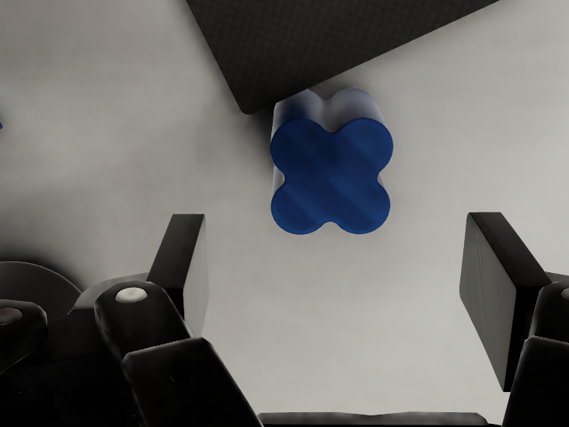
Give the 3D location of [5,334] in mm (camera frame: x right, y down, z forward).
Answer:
(-41, 18, 102)

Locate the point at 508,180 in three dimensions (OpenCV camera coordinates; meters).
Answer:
(0.080, -0.012, 0.248)

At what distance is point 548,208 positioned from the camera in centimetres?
25.2

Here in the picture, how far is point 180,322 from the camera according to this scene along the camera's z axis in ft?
0.34

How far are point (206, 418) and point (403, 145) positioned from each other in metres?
0.18

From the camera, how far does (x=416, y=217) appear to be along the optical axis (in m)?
0.25

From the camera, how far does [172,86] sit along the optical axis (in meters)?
0.24

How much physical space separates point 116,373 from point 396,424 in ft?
0.13

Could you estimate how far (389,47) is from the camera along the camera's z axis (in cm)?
21.6

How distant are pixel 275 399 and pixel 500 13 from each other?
0.17 meters

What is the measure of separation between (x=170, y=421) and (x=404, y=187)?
7.21 inches

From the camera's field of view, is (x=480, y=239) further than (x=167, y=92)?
No

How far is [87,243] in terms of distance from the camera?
0.26 m

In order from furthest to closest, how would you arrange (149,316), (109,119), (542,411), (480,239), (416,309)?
(416,309) → (109,119) → (480,239) → (149,316) → (542,411)

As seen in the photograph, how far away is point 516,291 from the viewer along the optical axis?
12.1 cm

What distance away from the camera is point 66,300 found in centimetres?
24.7
